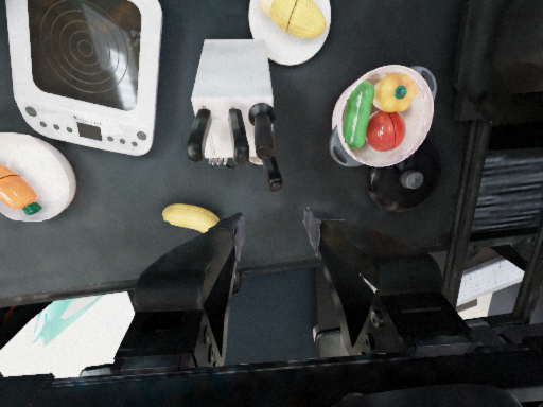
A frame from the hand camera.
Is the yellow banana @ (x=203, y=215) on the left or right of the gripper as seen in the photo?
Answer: left
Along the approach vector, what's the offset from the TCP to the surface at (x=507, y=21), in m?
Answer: 0.210
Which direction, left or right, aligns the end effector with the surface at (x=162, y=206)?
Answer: left
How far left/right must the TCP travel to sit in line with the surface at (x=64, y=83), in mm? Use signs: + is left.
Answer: 226
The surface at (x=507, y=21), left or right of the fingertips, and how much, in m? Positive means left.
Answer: -0.289
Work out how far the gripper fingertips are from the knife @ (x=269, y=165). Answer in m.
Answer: 0.076
